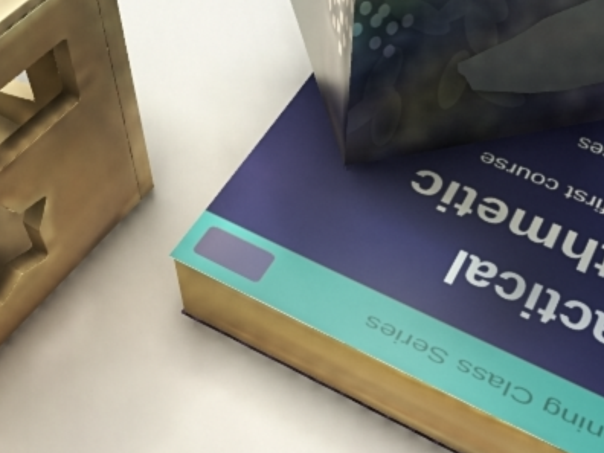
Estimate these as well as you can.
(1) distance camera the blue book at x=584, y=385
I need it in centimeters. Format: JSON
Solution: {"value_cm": 31.8}
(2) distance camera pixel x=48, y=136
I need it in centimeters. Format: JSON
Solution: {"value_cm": 33.9}
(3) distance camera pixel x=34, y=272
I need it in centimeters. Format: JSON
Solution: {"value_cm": 37.2}
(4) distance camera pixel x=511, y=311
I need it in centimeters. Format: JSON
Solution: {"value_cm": 33.5}
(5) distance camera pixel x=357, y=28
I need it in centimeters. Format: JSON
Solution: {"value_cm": 31.4}
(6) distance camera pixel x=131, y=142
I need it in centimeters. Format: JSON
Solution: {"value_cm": 38.7}
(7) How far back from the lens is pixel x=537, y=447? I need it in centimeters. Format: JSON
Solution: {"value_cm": 31.6}
